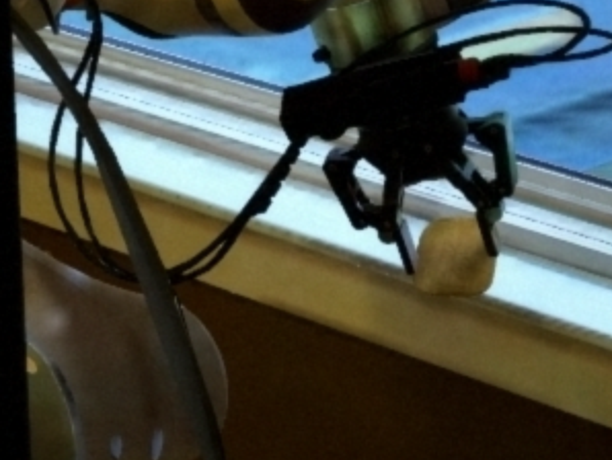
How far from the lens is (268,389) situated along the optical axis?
9.505ft

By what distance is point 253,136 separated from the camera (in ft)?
9.67

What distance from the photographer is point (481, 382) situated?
2696 mm

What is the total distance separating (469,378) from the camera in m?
2.71

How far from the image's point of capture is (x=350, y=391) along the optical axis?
2817mm

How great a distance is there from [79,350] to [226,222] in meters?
0.96

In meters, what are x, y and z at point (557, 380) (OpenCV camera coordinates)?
(0.186, 0.112, 2.599)

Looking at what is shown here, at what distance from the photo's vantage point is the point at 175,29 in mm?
2462

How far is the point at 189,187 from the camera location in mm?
2878

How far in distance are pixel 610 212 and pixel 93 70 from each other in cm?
46.5

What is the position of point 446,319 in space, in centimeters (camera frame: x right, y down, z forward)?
(10.7, 6.8, 267.6)

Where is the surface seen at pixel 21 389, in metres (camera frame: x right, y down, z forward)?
(-0.121, 0.068, 1.497)

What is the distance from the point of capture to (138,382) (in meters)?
1.91

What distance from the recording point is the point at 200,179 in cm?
289.9

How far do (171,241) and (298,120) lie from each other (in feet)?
1.62
